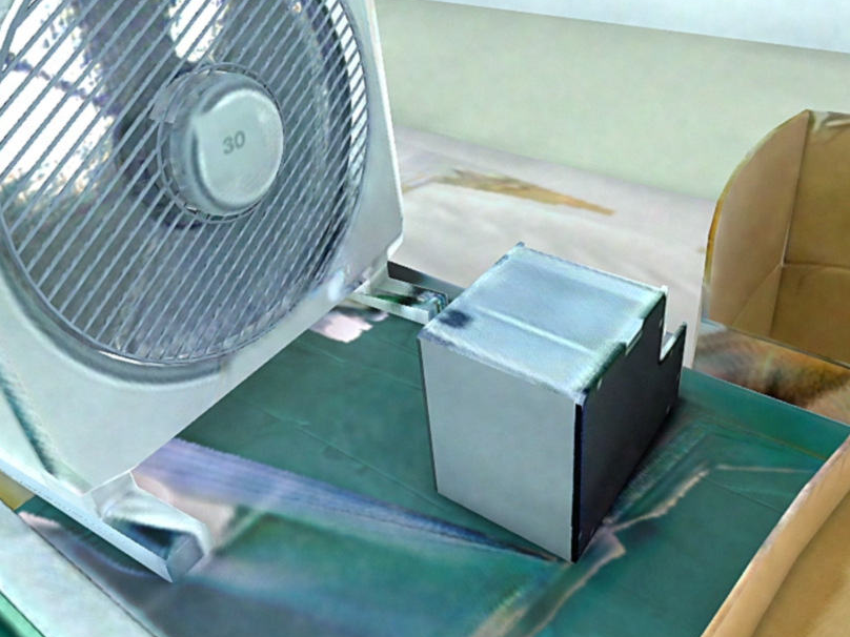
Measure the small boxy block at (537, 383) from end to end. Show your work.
True size: about 18.9 cm
Edges: (471, 510), (598, 269)
Size in pixels = sqrt((598 - 471)^2 + (510 - 269)^2) = 272 px
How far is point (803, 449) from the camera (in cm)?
55.2
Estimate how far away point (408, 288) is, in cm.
71.9
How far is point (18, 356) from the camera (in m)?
0.415
